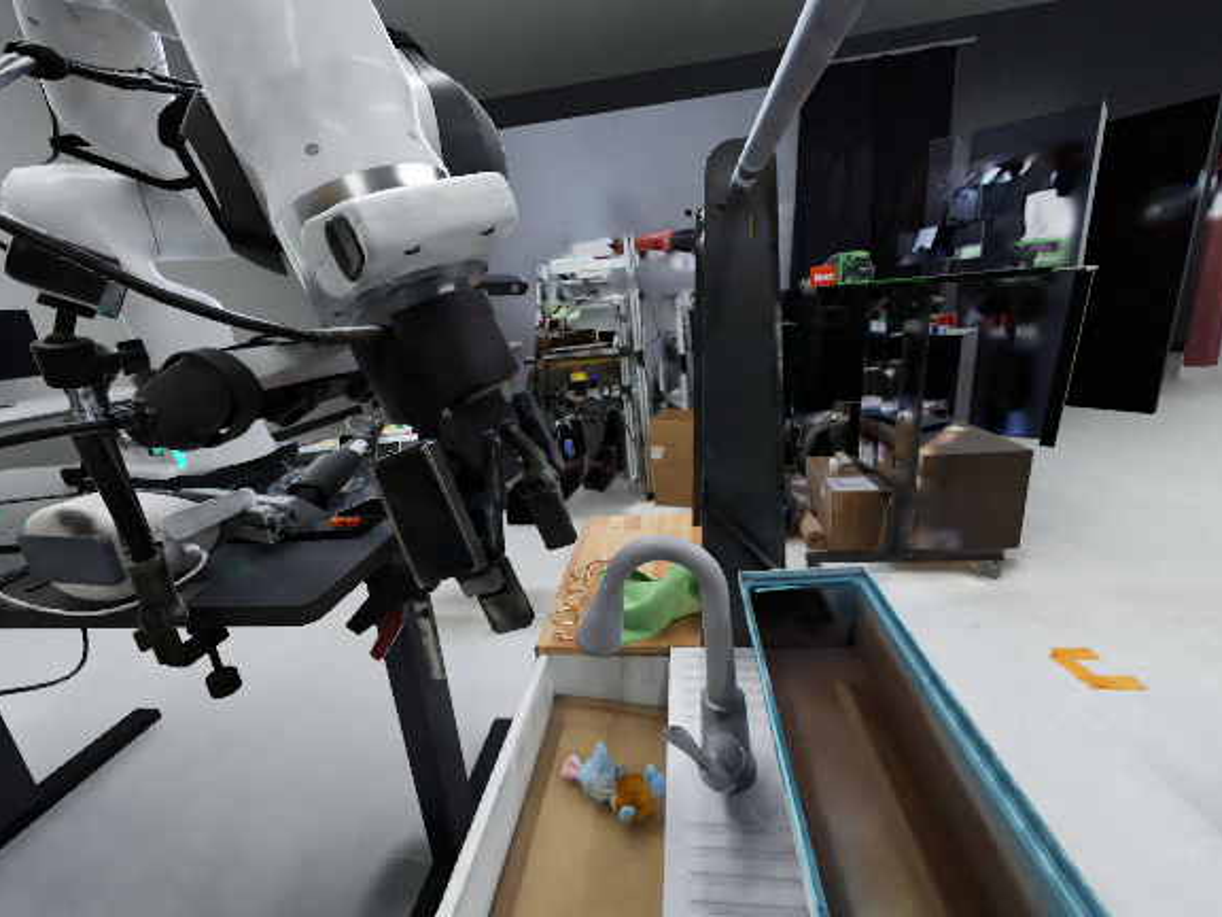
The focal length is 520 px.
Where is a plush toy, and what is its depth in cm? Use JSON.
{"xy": [637, 790], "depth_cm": 50.7}
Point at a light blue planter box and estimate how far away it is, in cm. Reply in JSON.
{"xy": [955, 828], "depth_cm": 27.1}
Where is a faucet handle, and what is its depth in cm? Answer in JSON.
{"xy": [726, 765], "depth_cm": 38.7}
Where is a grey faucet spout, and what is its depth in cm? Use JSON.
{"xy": [595, 637], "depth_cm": 41.1}
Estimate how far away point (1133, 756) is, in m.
1.056
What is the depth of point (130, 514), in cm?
37.5
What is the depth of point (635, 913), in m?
0.434
